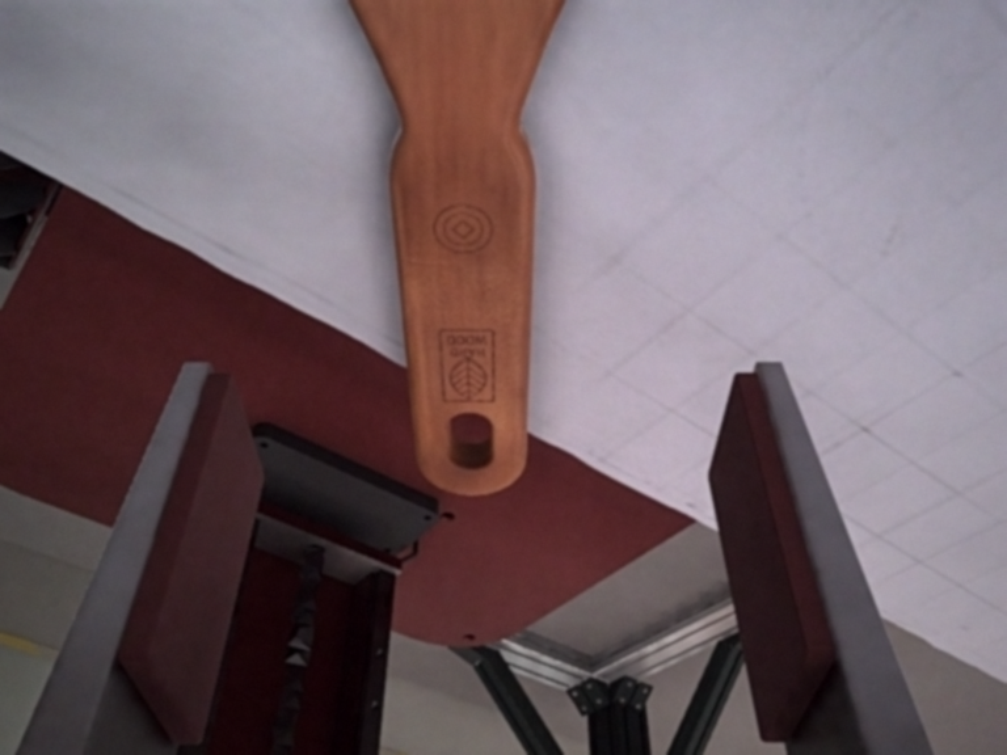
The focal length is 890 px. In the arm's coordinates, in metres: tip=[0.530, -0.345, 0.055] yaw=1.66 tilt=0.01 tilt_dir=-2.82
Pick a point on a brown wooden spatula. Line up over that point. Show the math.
Brown wooden spatula: pixel (441, 58)
Going straight down, the gripper lands at: (488, 252)
Error right in the image ≈ -0.007 m
Error up in the image ≈ 0.036 m
Image right, in the arm's axes = (cos(yaw), sin(yaw)) = (cos(1.66), sin(1.66)) = (-0.089, 0.996)
Image up, in the arm's axes = (-sin(yaw), cos(yaw)) = (-0.996, -0.089)
Move = error right × image right + error up × image up = -0.007 × (-0.089, 0.996) + 0.036 × (-0.996, -0.089) = (-0.035, -0.010) m
New position = tip + move = (0.530, -0.345) + (-0.035, -0.010) = (0.495, -0.355) m
Length of the move = √((-0.035)² + (-0.010)²) = 0.036 m
Lined up before moving (within 0.02 m)? 0.036 ≥ 0.02, so no
